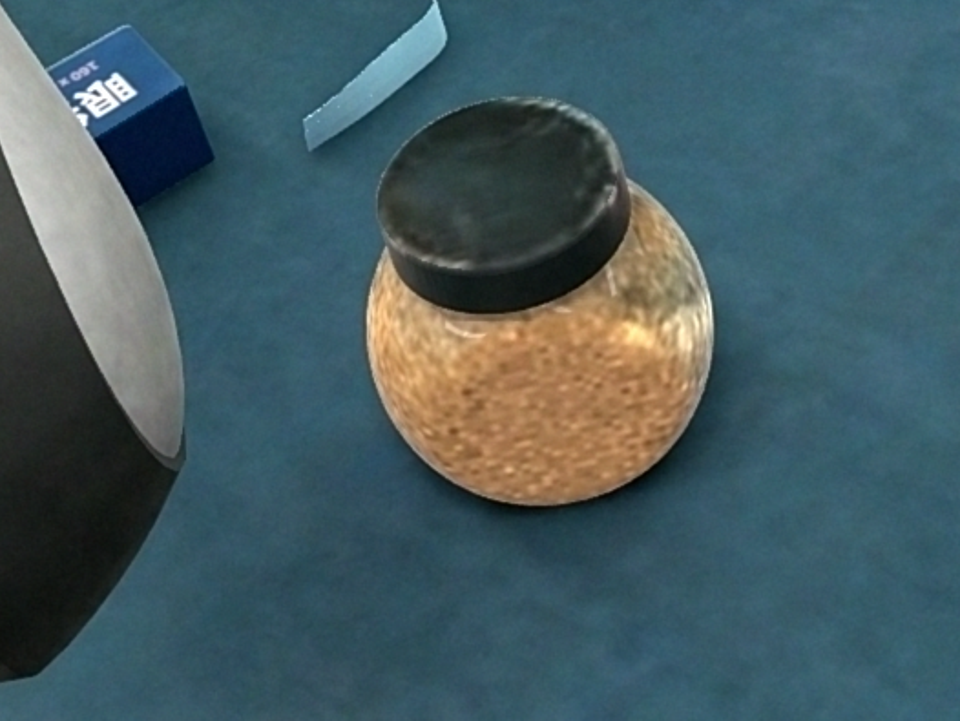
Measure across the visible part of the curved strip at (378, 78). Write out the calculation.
Physical span: about 6.3 cm
Opposite edges: (312, 149), (439, 13)
Apparent span = sqrt((439 - 312)^2 + (149 - 13)^2) = 186 px
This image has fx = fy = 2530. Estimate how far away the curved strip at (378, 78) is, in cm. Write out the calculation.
Depth = focal length * physical span / apparent span = 2530 * 6.3 / 186 = 85.7 cm
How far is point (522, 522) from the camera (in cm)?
69.2
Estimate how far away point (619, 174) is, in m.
0.644
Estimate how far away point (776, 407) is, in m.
0.703
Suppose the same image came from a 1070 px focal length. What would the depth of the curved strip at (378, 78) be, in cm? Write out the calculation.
Depth = focal length * physical span / apparent span = 1070 * 6.3 / 186 = 36.2 cm
